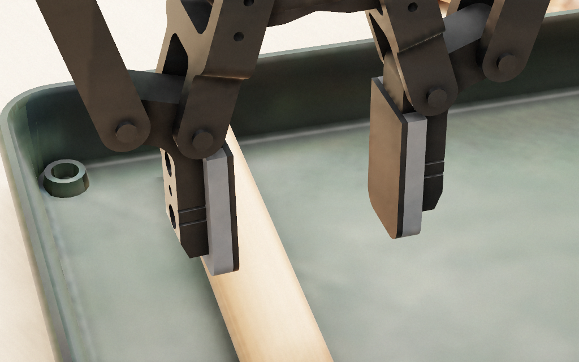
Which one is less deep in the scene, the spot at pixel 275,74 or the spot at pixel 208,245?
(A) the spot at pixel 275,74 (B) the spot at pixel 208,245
B
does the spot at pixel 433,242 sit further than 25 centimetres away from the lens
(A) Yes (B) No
A
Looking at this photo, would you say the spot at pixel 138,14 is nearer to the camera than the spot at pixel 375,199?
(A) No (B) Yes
A
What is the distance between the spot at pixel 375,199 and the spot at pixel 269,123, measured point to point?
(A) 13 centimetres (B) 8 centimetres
A
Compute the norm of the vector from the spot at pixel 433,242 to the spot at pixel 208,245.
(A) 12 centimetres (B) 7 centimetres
A
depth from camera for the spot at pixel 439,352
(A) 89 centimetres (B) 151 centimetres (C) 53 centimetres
C
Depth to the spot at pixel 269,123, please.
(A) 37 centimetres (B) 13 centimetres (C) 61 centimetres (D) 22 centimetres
C
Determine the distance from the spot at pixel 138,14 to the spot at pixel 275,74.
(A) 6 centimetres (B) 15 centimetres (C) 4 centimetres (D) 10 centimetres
D
